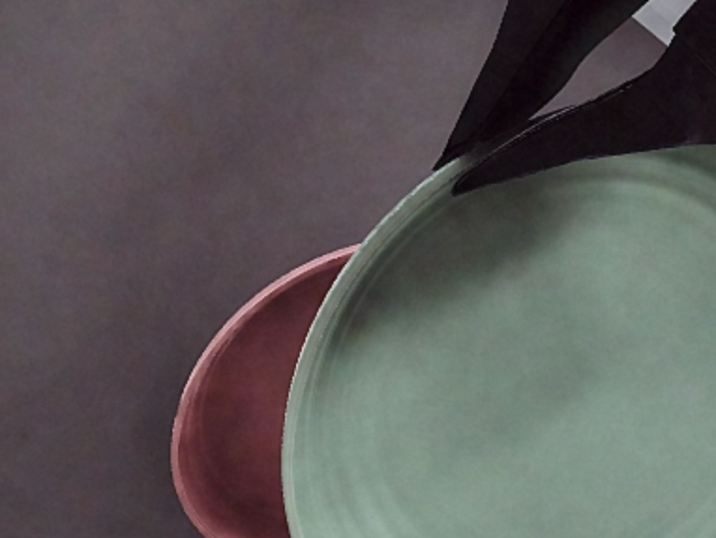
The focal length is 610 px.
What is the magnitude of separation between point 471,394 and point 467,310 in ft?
0.094

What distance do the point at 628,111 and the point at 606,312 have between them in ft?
0.331

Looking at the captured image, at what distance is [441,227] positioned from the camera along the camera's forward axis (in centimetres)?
18.4

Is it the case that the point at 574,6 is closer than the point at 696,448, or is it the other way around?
the point at 574,6

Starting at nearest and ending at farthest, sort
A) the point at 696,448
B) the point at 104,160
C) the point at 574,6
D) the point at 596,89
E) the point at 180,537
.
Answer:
the point at 574,6 < the point at 696,448 < the point at 180,537 < the point at 596,89 < the point at 104,160

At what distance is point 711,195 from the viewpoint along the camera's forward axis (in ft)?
0.671

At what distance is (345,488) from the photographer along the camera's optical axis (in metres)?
0.201

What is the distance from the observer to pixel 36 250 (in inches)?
17.82

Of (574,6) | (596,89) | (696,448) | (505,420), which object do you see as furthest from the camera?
(596,89)

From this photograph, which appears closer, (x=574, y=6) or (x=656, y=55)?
(x=574, y=6)

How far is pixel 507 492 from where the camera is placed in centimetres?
22.0

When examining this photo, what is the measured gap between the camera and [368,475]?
20.4 cm

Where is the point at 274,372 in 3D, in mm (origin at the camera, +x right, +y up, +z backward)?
(-43, -50, -299)

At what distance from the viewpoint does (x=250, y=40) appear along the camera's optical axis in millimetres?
471

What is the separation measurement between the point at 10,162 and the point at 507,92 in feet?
1.553

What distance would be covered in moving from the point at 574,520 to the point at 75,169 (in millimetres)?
418

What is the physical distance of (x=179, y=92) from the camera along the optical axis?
1.537ft

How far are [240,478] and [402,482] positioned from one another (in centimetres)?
14.2

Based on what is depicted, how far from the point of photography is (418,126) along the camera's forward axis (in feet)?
1.439

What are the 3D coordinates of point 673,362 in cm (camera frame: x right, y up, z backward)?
(9.9, -2.9, -22.1)

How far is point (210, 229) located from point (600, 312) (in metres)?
0.299

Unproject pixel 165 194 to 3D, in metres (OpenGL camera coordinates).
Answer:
(-0.150, 0.058, -0.450)

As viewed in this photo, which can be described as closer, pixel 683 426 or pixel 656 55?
pixel 683 426
